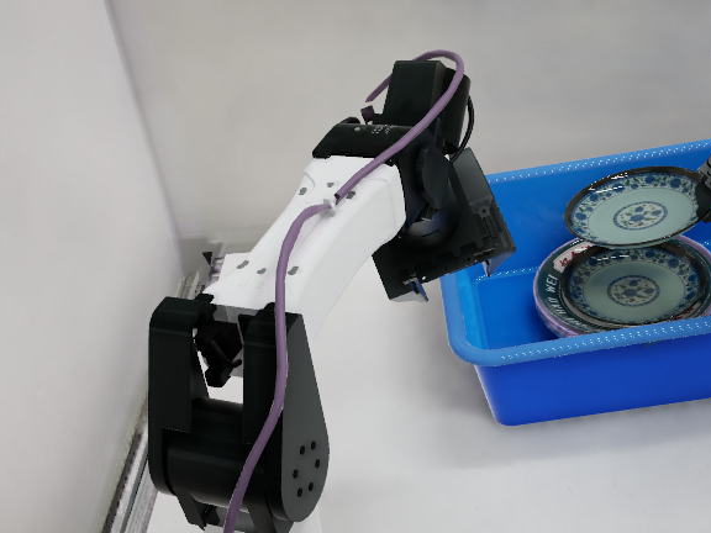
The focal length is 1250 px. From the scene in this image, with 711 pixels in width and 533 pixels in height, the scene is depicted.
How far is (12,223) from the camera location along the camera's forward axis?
1157 millimetres

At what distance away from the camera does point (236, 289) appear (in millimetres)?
736

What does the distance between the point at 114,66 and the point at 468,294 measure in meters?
0.493

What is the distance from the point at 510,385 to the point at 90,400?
44.7 cm

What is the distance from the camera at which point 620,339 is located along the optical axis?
3.817ft

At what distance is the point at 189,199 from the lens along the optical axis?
5.234ft

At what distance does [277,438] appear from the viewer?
69.5cm

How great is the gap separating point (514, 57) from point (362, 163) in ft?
2.087

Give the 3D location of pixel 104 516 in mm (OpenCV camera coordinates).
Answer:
(-270, 269, 1335)

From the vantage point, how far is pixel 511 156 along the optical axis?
1.510m

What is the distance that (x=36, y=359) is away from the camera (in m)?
1.190

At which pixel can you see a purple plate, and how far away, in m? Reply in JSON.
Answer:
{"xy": [709, 253], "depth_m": 1.362}

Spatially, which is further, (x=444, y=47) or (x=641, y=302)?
(x=444, y=47)

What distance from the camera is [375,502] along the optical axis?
1.221 metres

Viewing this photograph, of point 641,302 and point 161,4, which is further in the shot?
point 161,4

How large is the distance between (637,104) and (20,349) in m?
0.750

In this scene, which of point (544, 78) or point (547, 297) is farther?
point (544, 78)

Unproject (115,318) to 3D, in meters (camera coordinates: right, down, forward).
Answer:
(-0.274, 0.060, 1.415)
